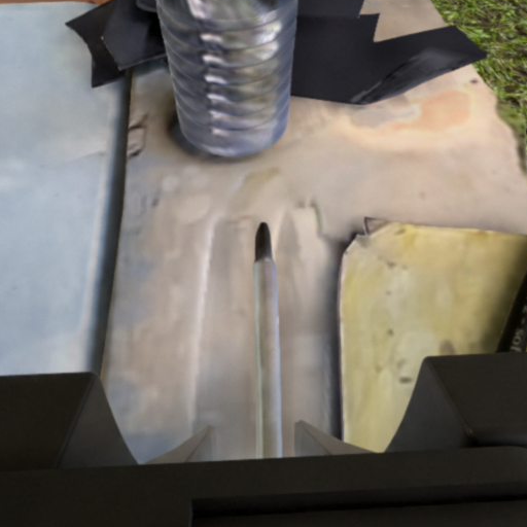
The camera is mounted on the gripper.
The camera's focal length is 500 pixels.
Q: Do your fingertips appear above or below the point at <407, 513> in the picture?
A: Above
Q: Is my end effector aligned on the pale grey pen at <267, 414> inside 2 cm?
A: Yes
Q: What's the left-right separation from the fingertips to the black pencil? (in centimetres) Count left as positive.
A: -9.8
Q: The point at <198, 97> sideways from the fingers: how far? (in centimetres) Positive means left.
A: 2.1
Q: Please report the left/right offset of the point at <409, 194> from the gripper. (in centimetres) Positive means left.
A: -8.0
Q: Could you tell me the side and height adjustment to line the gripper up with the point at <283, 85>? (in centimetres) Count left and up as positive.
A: [-1.9, 7.6]
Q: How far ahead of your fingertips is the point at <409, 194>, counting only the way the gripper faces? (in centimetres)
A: 11.5
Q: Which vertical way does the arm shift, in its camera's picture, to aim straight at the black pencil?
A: up
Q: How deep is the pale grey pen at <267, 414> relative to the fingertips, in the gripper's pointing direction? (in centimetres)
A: 1.4
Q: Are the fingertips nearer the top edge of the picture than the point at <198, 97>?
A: No
